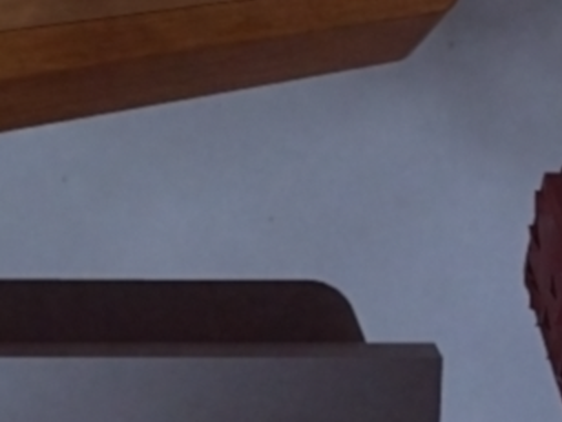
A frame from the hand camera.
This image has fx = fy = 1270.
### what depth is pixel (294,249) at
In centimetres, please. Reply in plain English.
Roughly 34 centimetres.

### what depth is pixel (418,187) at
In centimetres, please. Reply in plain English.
Roughly 33 centimetres.

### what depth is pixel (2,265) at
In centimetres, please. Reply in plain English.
Roughly 39 centimetres.

